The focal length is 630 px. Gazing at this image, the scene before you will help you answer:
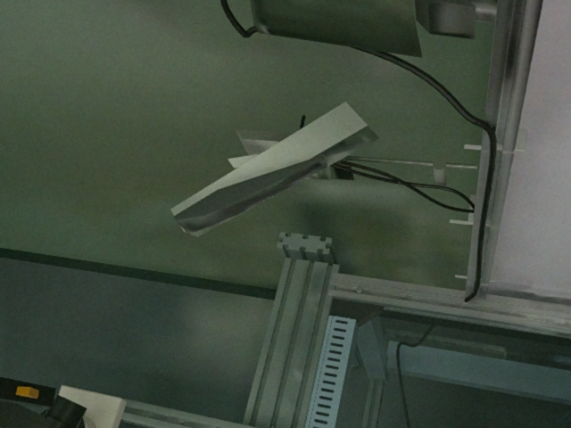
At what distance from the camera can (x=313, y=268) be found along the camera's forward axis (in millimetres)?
985

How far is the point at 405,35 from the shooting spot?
1.573ft

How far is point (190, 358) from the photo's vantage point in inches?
69.40

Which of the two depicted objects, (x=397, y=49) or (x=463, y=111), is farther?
(x=463, y=111)

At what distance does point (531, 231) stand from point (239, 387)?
1120mm

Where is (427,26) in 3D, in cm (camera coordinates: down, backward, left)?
(-14.1, -47.0, -10.7)

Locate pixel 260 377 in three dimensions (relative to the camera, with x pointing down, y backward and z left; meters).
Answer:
(0.240, -0.918, 0.037)

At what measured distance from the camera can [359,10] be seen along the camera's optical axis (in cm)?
48.3

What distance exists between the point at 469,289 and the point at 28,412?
0.61 metres

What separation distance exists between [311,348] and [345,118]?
45.8 centimetres

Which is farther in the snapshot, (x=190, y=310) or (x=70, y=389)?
(x=190, y=310)

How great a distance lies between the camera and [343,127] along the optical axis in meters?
0.58

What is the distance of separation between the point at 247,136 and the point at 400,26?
0.26 meters

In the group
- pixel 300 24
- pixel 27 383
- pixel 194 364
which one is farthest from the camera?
pixel 194 364

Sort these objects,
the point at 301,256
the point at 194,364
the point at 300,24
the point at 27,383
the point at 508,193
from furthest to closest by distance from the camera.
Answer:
the point at 194,364 → the point at 301,256 → the point at 508,193 → the point at 27,383 → the point at 300,24

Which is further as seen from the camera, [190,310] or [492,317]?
[190,310]

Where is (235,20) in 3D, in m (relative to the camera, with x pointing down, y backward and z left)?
(-0.182, -0.589, 0.047)

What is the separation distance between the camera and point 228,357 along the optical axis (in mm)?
1742

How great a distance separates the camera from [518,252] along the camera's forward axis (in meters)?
0.82

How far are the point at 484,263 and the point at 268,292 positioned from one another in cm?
100.4

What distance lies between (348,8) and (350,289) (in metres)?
0.55

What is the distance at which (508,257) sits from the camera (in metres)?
0.84

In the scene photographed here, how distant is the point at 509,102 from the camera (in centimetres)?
53.3
